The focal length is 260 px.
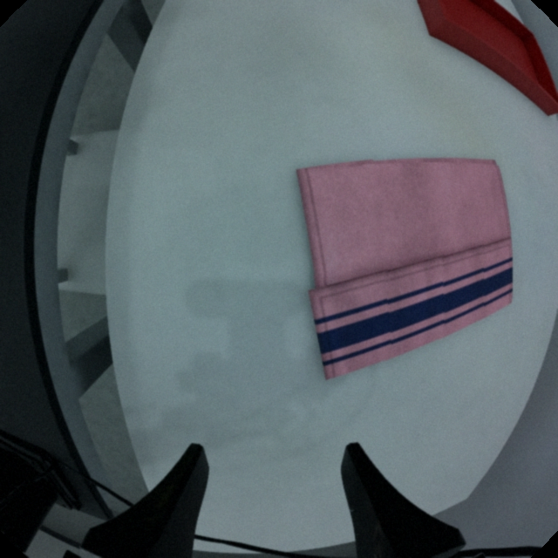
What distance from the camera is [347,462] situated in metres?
0.094

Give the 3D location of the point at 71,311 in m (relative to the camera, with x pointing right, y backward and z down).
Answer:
(-0.913, -0.881, 0.144)

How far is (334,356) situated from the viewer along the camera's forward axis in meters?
0.205

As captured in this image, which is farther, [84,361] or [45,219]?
[84,361]

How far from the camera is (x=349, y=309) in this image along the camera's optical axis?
200 mm

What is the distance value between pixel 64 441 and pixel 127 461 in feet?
4.748

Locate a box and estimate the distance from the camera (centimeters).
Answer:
(432,30), 17.0 centimeters

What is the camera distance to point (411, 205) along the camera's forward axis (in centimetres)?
19.9

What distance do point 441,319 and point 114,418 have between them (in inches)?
55.37

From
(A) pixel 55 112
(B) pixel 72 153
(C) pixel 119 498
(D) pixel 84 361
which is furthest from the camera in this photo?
(B) pixel 72 153

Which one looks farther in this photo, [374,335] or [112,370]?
[112,370]

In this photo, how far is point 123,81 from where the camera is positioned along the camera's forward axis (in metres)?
0.745

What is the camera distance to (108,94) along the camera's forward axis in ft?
2.448

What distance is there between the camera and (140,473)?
105.6cm

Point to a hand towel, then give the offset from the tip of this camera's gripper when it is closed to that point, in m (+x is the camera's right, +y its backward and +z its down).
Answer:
(396, 283), offset (0.100, -0.099, -0.082)

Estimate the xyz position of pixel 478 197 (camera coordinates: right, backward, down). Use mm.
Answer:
(210, -207, -86)

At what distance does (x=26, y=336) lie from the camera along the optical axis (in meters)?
0.115

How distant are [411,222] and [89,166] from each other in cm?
84.2

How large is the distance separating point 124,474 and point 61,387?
1.597m
